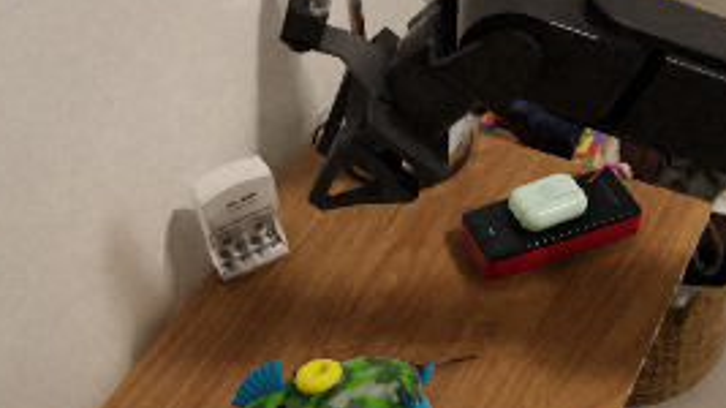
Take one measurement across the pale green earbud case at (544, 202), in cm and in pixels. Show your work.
Physical size ≈ 6.5 cm
Edge pixels: (514, 214), (584, 188)
Apparent size = √((584 - 514)² + (214 - 188)²) = 75 px
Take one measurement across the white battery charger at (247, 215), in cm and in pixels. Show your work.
Physical size ≈ 7.0 cm
Edge pixels: (204, 229), (279, 206)
Apparent size = √((279 - 204)² + (229 - 206)²) = 78 px
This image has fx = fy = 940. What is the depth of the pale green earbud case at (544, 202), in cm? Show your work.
Depth = focal length · physical size / apparent size = 940 · 6.5 / 75 = 81.5 cm
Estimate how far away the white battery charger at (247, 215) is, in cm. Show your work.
Depth = focal length · physical size / apparent size = 940 · 7.0 / 78 = 84.4 cm
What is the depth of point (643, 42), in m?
0.538
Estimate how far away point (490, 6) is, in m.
0.530
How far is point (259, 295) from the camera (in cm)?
84.8
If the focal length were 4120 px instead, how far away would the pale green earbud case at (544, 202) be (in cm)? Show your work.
Depth = focal length · physical size / apparent size = 4120 · 6.5 / 75 = 357.1 cm
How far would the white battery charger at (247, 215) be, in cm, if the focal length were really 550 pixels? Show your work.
Depth = focal length · physical size / apparent size = 550 · 7.0 / 78 = 49.4 cm
